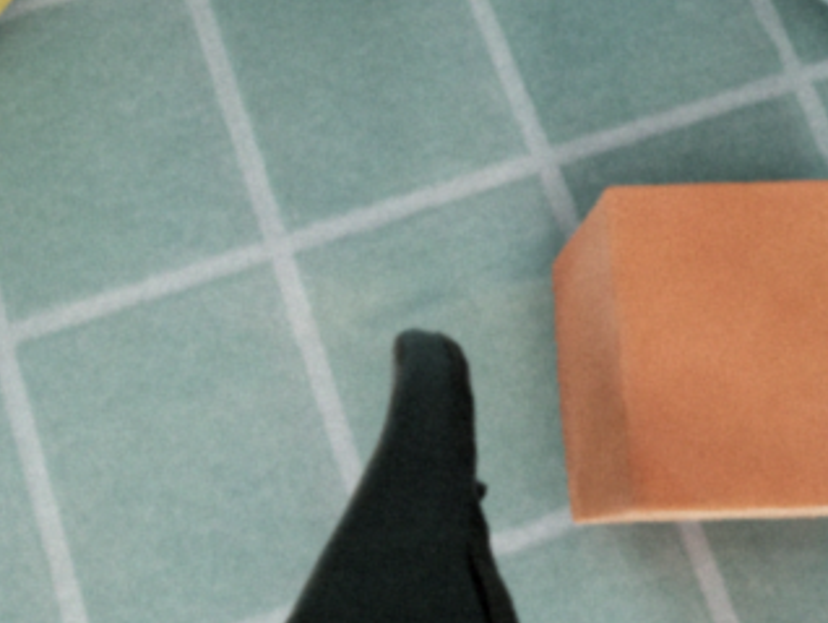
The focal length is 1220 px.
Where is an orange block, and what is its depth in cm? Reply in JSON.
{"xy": [732, 314], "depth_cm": 13.0}
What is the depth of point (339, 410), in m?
0.162
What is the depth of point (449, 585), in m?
0.079
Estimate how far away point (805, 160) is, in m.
0.171
